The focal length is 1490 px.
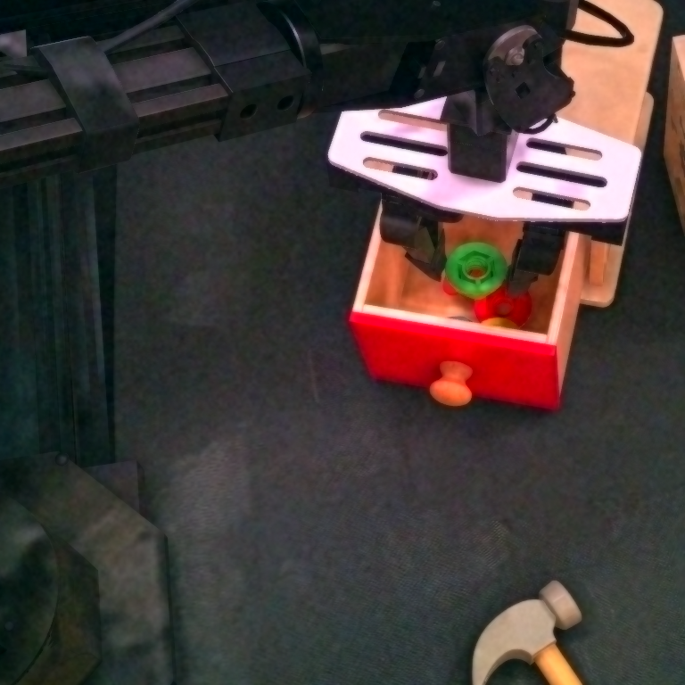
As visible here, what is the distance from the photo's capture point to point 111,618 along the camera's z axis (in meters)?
0.832

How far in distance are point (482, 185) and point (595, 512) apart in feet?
0.760

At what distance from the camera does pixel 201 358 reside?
92.8cm

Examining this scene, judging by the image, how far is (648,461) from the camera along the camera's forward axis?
86.4cm

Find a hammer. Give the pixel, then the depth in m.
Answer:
[520,629], 0.806 m

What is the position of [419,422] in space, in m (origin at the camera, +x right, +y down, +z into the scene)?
(0.046, 0.048, 0.892)

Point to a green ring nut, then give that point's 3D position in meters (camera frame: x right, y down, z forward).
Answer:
(492, 269), at (0.085, -0.041, 0.839)

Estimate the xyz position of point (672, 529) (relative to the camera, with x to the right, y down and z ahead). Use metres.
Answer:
(0.187, 0.106, 0.846)

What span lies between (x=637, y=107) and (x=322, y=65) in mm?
323

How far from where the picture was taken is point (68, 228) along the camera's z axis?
3.217ft

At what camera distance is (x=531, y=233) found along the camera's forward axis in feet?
2.436

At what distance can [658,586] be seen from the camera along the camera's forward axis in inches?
32.83

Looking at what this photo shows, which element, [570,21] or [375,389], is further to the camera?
[375,389]

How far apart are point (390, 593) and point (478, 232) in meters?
0.231

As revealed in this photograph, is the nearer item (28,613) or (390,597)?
(28,613)

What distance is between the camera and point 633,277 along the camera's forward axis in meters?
0.912

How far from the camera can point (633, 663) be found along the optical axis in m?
0.819

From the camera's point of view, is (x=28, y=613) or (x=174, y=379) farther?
(x=174, y=379)

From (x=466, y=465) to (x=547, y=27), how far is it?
30.2 cm
